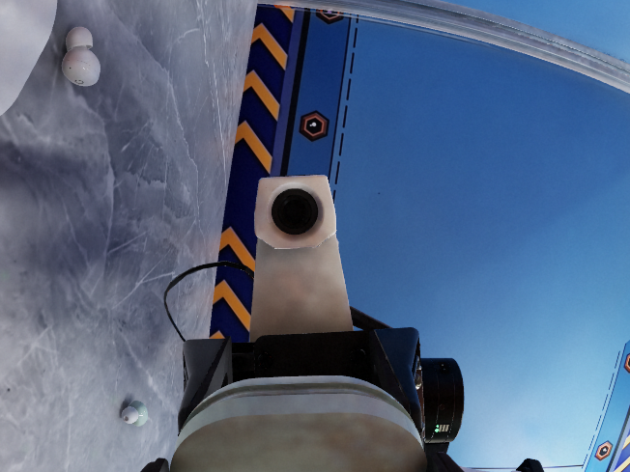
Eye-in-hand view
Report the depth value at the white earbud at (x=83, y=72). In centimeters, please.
16.5 centimeters
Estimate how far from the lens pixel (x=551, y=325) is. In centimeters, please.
69.8 centimeters
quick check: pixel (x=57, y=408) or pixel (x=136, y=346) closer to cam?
Pixel (x=57, y=408)
